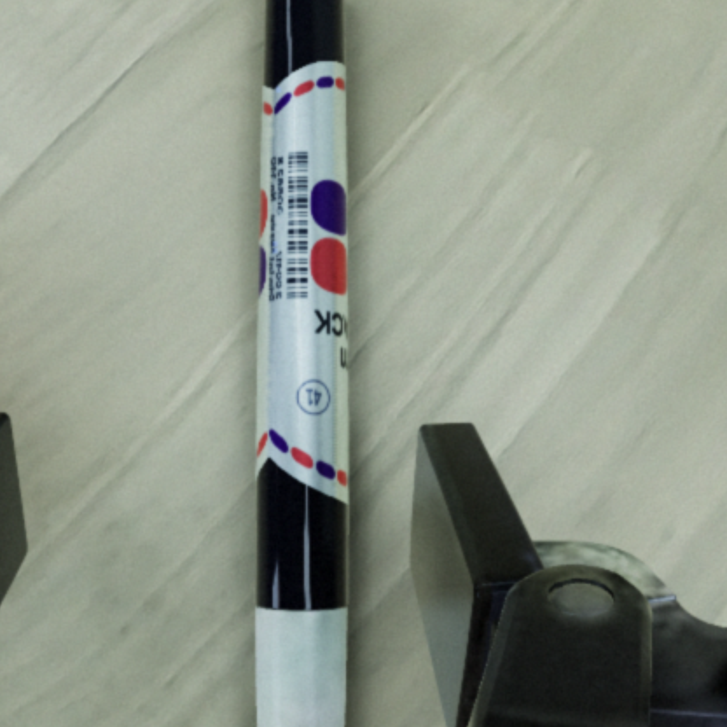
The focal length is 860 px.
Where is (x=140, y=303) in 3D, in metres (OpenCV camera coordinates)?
(-0.040, -0.010, 0.150)

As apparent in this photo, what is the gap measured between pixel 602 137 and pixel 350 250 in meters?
0.055

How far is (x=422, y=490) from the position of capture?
102mm

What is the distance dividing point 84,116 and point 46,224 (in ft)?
0.077

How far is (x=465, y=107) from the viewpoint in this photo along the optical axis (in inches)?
6.29

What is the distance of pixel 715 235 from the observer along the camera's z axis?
0.514ft

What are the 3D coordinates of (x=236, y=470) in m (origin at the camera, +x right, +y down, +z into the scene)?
(-0.021, 0.019, 0.146)

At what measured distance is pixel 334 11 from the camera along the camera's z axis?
0.149 m

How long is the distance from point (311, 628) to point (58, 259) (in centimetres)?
8.0

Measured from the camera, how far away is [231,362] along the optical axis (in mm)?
149

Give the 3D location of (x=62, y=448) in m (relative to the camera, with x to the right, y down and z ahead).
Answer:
(-0.052, 0.016, 0.145)

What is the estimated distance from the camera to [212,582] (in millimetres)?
142

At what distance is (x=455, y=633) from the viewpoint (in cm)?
8.1

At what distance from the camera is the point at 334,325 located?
138 mm

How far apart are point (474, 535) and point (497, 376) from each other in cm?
7.2

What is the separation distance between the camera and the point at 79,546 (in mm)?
142
